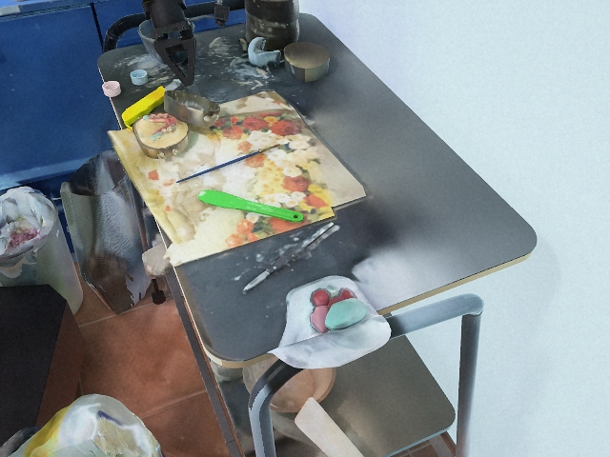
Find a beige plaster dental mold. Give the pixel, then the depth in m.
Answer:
[161, 143], 0.940 m

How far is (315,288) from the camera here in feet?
2.455

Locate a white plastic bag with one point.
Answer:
(304,349)

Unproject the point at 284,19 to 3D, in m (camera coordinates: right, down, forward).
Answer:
(-0.042, -0.428, 1.179)

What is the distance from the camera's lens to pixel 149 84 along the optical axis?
1118mm

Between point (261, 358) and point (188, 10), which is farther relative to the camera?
point (188, 10)

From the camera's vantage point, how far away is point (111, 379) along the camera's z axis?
1.679 metres

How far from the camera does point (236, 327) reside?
2.363 feet

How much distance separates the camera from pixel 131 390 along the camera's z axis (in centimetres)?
165.4

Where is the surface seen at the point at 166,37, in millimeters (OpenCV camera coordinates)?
(-243, -334, 1008)

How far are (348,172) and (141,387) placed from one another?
3.478 ft

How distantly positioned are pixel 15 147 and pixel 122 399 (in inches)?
30.32

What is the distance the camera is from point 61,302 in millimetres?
1560

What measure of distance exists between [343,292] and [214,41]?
0.742 meters

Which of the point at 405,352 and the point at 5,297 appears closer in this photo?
the point at 405,352

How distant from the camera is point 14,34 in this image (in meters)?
1.417

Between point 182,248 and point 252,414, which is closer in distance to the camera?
point 252,414

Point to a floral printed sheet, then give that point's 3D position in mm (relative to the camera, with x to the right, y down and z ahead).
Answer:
[241, 132], at (-111, -167, 1007)

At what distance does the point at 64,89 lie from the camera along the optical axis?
1.558m

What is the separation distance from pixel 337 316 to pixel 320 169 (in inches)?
12.35
